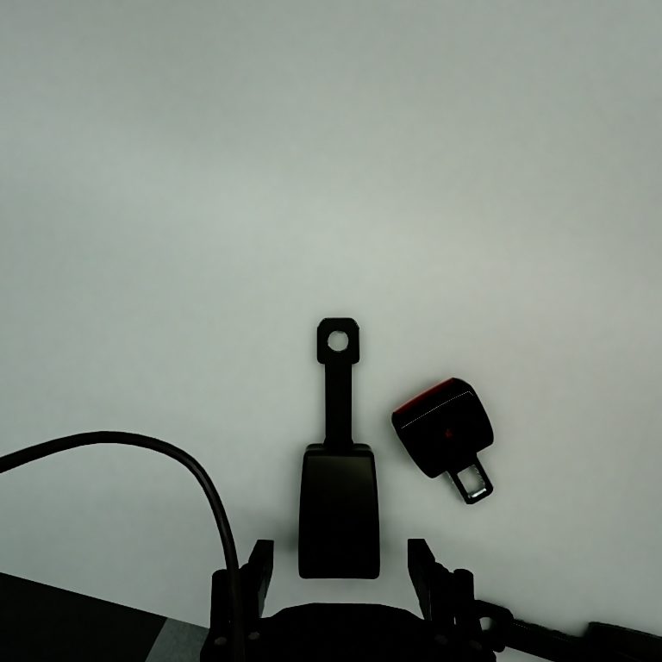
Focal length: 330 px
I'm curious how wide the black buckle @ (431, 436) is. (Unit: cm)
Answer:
5.0 cm
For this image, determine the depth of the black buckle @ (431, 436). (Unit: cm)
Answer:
19.0 cm
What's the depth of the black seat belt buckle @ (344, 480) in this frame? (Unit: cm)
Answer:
19.7 cm
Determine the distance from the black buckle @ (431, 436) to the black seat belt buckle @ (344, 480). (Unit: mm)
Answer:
58 mm
